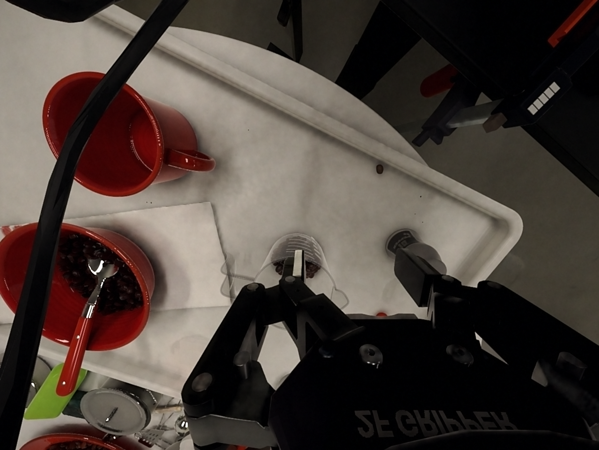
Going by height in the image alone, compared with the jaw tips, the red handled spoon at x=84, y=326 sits lower.
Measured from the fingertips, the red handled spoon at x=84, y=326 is 31.8 centimeters away.
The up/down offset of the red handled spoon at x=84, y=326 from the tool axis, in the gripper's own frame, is 11.9 centimeters down.
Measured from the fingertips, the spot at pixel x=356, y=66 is 44.2 centimeters away.
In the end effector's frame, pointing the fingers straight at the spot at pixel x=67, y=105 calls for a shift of 22.1 centimeters left and 11.0 centimeters up.
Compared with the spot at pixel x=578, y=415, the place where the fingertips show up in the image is higher.
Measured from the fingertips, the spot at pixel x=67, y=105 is 25.0 centimeters away.
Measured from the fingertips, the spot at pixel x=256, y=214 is 14.3 centimeters away.
